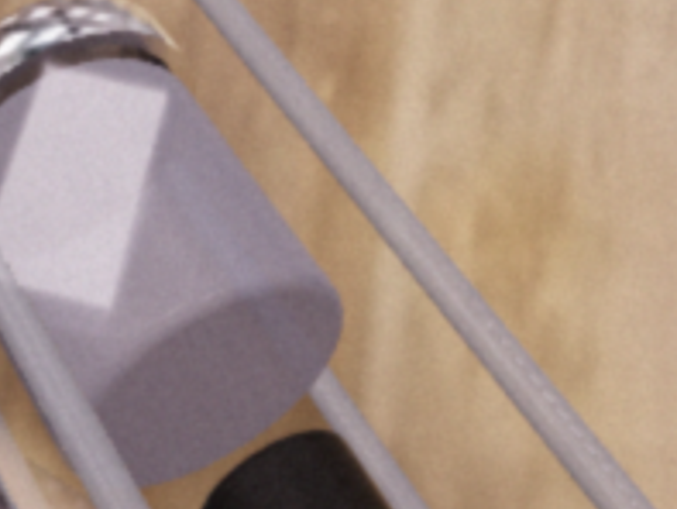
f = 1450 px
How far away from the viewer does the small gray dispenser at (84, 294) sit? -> 117 millimetres
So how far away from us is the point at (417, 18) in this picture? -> 188 millimetres
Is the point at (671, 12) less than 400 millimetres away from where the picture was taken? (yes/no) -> yes
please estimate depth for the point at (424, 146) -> 177 millimetres
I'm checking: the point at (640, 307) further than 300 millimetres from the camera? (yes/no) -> no
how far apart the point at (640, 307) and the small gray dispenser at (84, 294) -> 73 millimetres
